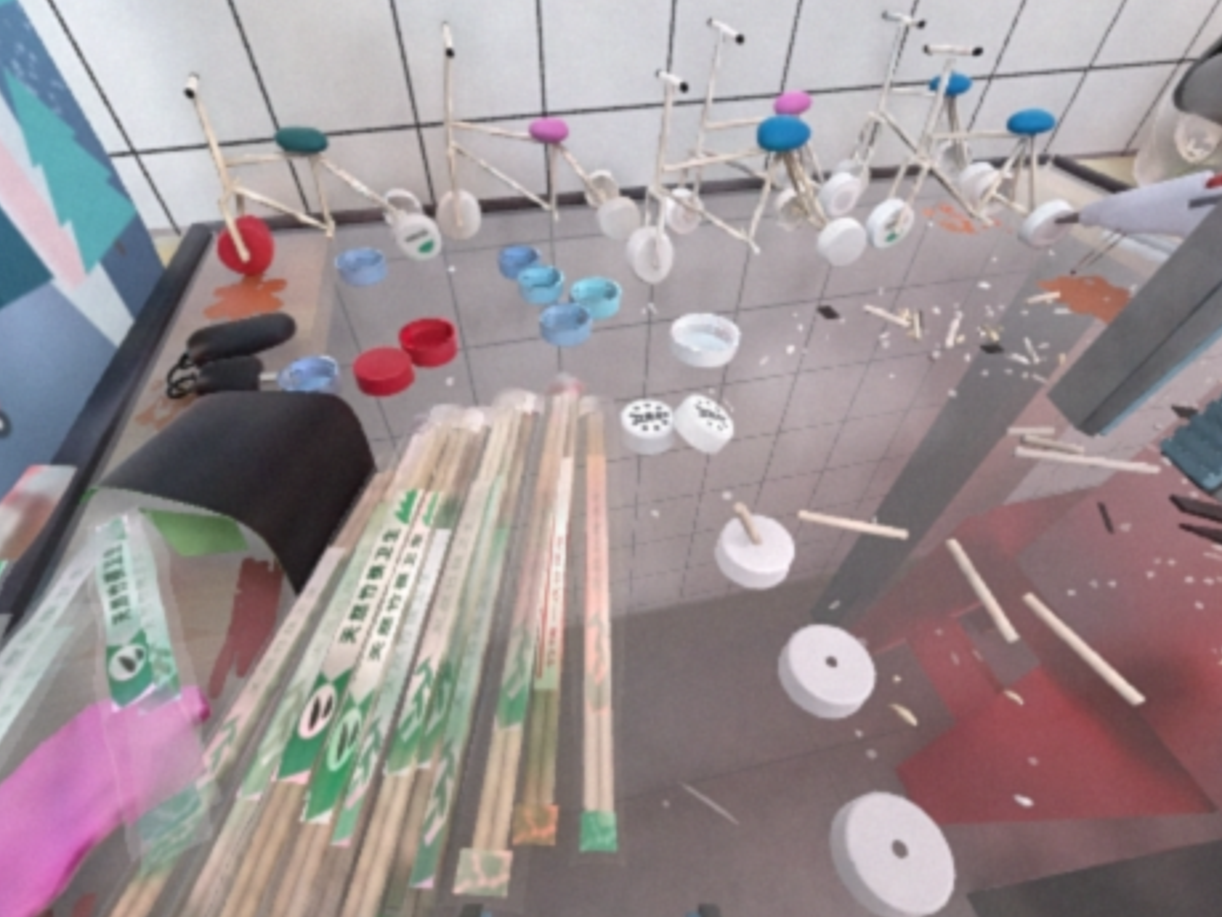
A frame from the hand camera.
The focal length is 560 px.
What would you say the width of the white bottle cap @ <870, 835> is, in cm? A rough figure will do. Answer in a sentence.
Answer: The estimated width of the white bottle cap @ <870, 835> is 3 cm.
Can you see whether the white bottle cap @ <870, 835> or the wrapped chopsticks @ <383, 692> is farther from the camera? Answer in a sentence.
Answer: Comparing how far the white bottle cap @ <870, 835> and the wrapped chopsticks @ <383, 692> are from the camera, the farther is the wrapped chopsticks.
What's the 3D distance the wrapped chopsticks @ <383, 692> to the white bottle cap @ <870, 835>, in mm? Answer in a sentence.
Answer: The distance of the wrapped chopsticks @ <383, 692> from the white bottle cap @ <870, 835> is about 154 mm.
